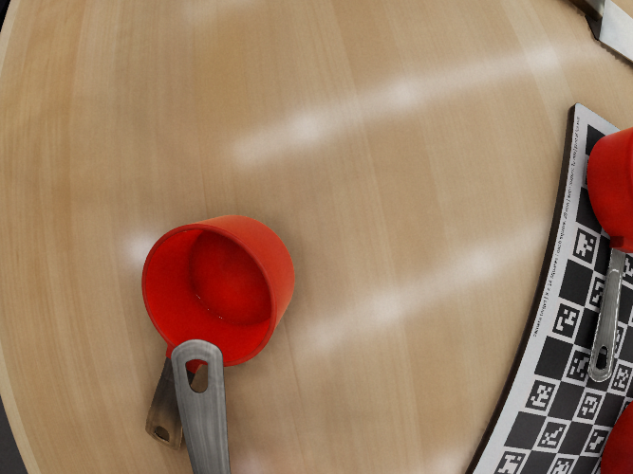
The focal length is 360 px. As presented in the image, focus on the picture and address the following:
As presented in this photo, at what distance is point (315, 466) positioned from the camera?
0.15 m

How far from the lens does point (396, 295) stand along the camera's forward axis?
6.15 inches

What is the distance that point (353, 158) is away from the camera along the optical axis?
16.2cm

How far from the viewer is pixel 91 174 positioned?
0.17m

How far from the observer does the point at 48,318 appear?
0.519 ft

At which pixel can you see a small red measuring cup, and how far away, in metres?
(206, 287), 0.153 metres

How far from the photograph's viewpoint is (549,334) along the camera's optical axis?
14.6cm

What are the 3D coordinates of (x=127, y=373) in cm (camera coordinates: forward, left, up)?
(15.5, 9.6, -6.7)

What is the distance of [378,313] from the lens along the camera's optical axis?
15.6cm

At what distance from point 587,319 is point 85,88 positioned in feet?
1.00

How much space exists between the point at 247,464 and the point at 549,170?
216 mm

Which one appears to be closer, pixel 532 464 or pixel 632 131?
pixel 632 131

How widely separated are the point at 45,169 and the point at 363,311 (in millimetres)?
194

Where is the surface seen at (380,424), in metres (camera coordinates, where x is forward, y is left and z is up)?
(0.151, -0.030, -0.087)

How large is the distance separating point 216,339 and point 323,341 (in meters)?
0.05

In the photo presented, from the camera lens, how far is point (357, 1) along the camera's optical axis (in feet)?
0.56

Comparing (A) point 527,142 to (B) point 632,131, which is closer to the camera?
(B) point 632,131
